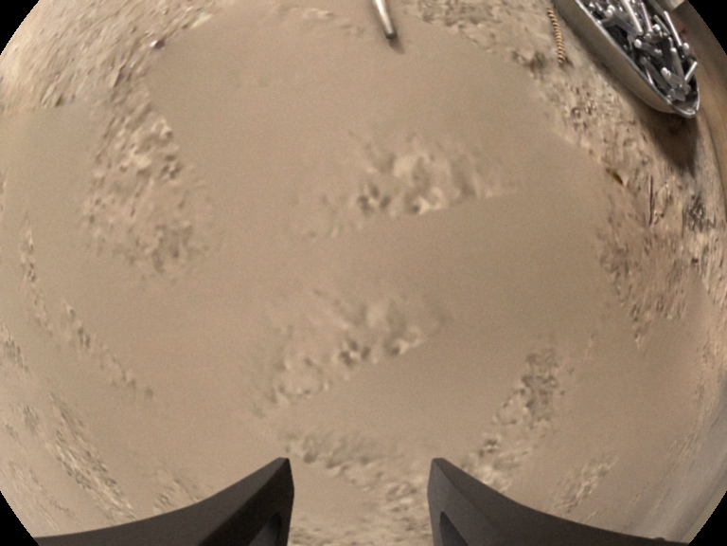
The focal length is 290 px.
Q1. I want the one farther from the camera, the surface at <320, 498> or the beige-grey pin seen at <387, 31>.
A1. The surface at <320, 498> sits farther back.

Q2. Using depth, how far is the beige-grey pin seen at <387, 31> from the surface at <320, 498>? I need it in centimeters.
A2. That's roughly 28.9 cm.

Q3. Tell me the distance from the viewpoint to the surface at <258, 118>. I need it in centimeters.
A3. Roughly 13.2 cm from the viewpoint.

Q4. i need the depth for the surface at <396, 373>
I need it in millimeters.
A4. About 147 mm.

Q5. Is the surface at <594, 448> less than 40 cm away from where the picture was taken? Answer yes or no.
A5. yes

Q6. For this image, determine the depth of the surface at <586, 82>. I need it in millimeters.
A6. Approximately 140 mm.

